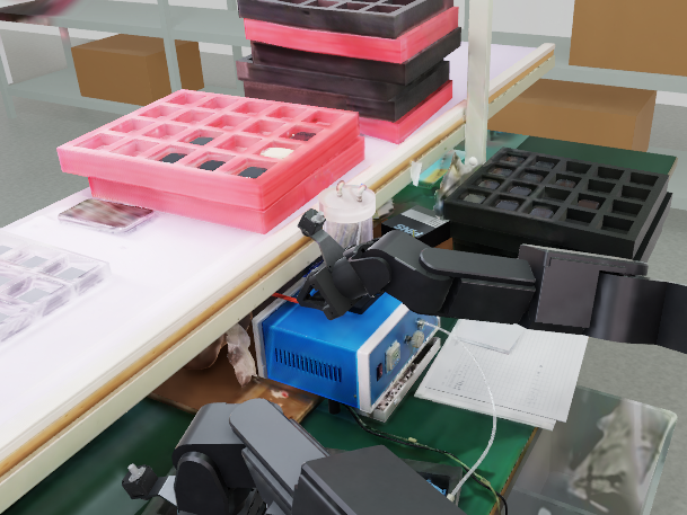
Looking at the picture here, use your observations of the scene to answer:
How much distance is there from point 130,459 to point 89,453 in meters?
0.062

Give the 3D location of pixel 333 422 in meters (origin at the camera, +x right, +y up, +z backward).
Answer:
(-0.014, -0.238, -1.085)

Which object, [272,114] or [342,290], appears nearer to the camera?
[342,290]

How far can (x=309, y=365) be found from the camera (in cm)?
106.5

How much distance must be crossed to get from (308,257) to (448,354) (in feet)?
0.974

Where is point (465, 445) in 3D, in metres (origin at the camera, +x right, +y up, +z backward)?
(0.167, -0.259, -1.027)

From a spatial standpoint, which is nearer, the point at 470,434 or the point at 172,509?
the point at 172,509

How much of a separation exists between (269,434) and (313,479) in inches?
4.61

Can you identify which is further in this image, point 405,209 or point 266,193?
point 405,209

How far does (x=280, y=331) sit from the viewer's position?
3.495 ft

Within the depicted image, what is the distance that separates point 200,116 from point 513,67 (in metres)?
0.804

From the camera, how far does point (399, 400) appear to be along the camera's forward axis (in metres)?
1.114

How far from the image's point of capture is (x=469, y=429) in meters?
1.054

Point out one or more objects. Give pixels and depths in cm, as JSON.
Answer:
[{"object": "clear plastic tray", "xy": [7, 264], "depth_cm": 99.4}, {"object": "black compartment tray", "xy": [385, 0], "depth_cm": 137.7}, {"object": "red trays", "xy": [175, 123], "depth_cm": 128.4}]

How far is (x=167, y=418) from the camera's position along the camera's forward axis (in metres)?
1.111

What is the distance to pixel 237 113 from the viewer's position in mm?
1319

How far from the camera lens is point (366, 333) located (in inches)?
40.95

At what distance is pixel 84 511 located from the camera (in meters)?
0.962
